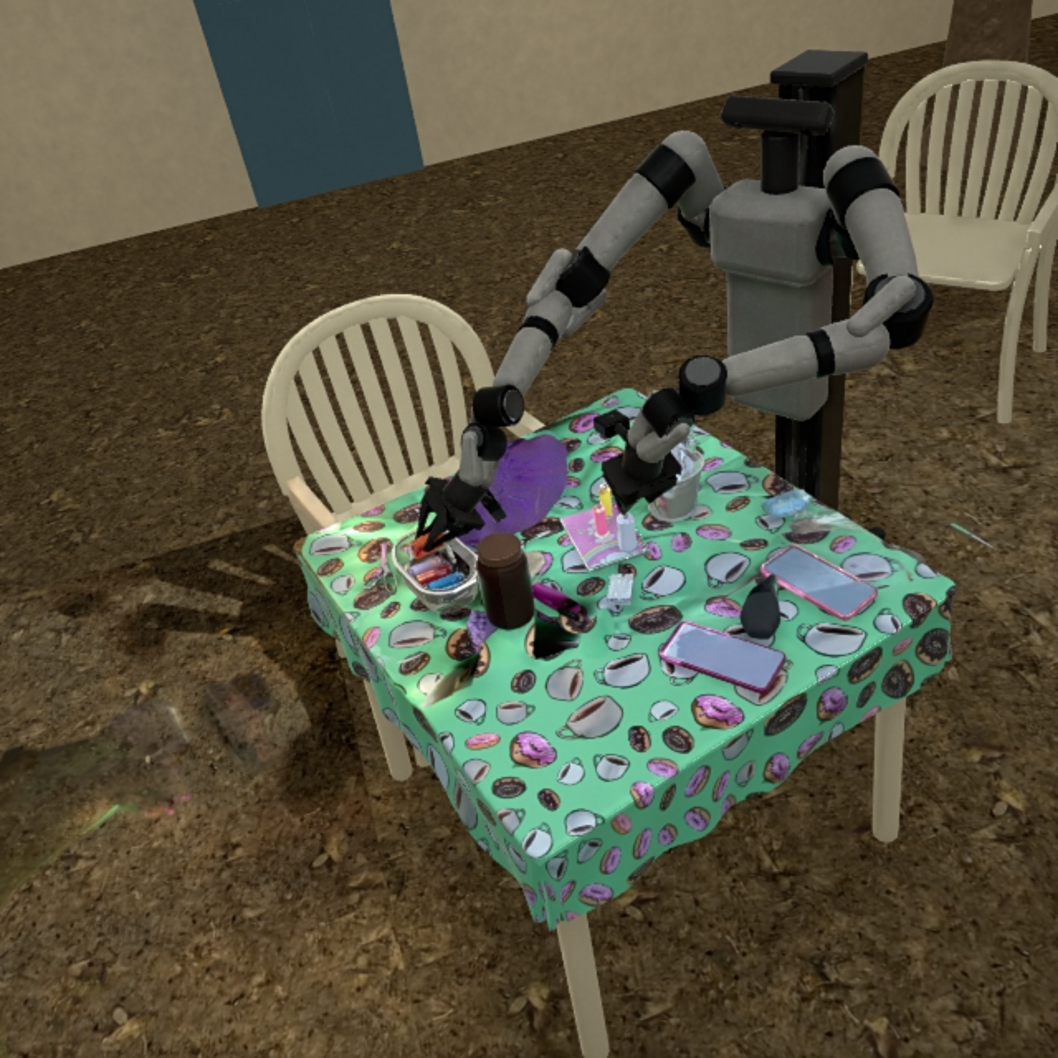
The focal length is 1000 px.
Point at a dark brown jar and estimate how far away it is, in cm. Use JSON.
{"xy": [513, 589], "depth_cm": 146.9}
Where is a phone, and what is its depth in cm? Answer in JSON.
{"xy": [827, 586], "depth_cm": 149.3}
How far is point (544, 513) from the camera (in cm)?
174.1
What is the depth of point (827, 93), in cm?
156.5
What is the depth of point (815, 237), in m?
1.569
